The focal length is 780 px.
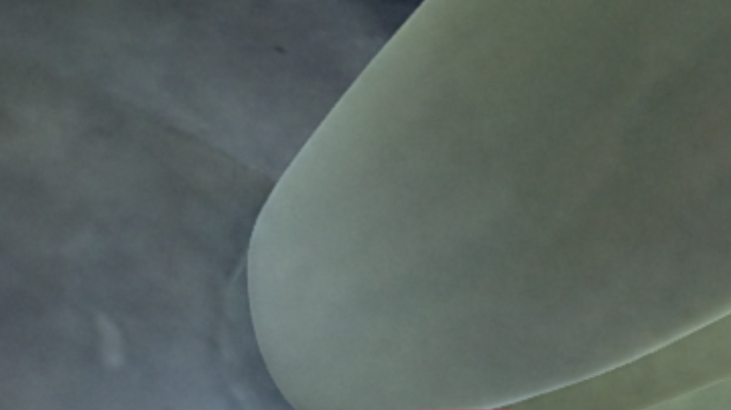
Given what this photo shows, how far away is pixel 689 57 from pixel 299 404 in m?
0.13

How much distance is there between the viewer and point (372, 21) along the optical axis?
309 millimetres

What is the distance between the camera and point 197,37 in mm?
252

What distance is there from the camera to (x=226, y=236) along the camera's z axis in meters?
0.22

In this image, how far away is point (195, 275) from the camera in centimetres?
20.9

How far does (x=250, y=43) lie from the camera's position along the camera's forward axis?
26.4 cm

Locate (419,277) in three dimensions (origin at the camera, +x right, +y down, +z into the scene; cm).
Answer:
(1.1, 1.4, 15.4)

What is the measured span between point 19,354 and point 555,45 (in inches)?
5.10

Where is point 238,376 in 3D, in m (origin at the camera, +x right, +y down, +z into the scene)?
(-0.032, 0.044, 0.201)

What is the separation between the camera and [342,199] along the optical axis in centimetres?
17.5

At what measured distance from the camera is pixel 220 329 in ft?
0.67

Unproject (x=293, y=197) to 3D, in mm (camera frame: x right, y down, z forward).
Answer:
(-17, -1, 194)

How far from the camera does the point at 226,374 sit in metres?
0.20

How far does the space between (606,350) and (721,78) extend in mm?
52

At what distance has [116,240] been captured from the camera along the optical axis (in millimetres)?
202

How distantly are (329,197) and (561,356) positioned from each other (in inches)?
2.61
